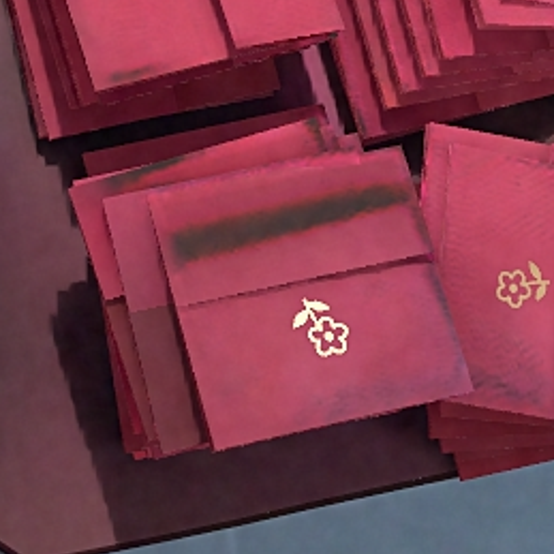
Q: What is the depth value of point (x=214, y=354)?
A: Point (x=214, y=354) sits about 1.34 metres away.
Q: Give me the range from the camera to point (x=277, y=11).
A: Estimated at 1.38 metres.
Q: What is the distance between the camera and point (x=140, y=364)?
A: 1.35 metres or so.
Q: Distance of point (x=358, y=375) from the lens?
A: Its depth is about 1.36 metres.
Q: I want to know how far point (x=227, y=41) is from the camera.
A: It's 1.38 metres away.
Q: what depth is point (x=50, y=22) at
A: It's roughly 1.43 metres from the lens.
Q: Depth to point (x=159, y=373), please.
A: 1.35 metres, roughly.
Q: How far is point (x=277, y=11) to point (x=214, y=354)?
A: Straight line: 0.18 metres.
